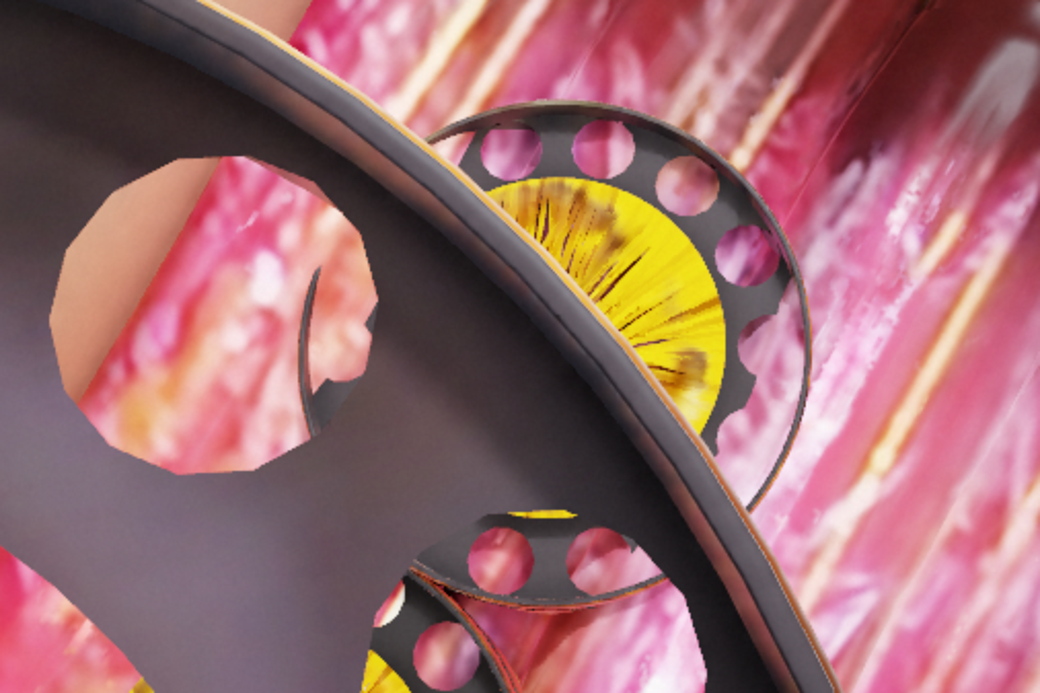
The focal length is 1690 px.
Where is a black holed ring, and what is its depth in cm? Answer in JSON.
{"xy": [311, 529], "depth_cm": 10.3}
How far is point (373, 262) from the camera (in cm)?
10.7
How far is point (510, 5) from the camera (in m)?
0.565
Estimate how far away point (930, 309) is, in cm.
51.7
